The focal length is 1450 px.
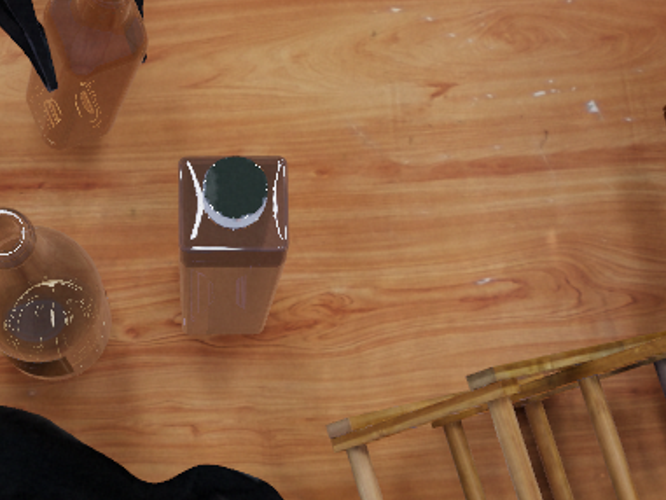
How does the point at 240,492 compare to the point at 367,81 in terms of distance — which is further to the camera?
the point at 367,81

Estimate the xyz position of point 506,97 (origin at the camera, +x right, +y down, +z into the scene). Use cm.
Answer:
(13.1, -11.6, 110.9)

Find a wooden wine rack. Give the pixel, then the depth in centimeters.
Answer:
(586, 375), 89.5 centimeters

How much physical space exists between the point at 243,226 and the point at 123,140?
32.9 cm

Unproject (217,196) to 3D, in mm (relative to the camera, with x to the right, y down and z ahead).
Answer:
(-60, -28, 751)

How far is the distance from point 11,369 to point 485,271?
35.3 centimetres

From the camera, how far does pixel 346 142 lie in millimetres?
1089

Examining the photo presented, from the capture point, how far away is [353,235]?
3.526 feet

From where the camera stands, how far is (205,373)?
1.043 m

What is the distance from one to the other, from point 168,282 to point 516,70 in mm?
310

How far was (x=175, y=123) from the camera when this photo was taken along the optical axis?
1079 millimetres

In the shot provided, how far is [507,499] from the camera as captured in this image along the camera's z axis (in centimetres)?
104.5

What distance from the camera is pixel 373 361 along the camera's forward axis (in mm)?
1056

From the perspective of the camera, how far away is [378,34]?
1.109 meters

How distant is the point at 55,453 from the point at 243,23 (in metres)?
0.351

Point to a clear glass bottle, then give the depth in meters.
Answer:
[107,39], 0.851 meters

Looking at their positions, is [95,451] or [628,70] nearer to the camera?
[95,451]

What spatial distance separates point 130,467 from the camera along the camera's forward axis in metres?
1.023
